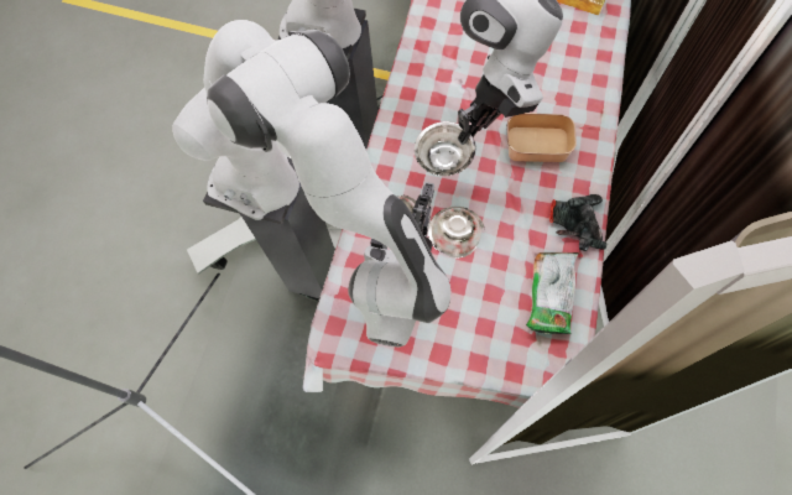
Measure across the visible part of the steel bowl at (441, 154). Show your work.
True size ≈ 13.3 cm
Edge pixels: (414, 148), (476, 148)
Size in pixels = 476 − 414 = 62 px
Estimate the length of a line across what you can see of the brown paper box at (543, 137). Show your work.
True size ≈ 16.6 cm
Edge pixels: (507, 137), (576, 137)
Size in pixels = 576 − 507 = 69 px
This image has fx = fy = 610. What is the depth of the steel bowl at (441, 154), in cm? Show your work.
Depth = focal length × true size ÷ size in pixels = 610 × 13.3 ÷ 62 = 130.9 cm
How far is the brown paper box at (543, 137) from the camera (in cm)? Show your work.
Depth = focal length × true size ÷ size in pixels = 610 × 16.6 ÷ 69 = 146.8 cm
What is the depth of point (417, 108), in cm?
157.0
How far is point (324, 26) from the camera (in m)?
1.561
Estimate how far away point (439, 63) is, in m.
1.618
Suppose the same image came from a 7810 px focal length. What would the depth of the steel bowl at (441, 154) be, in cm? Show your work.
Depth = focal length × true size ÷ size in pixels = 7810 × 13.3 ÷ 62 = 1675.4 cm
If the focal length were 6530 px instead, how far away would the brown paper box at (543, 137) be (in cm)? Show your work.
Depth = focal length × true size ÷ size in pixels = 6530 × 16.6 ÷ 69 = 1571.0 cm
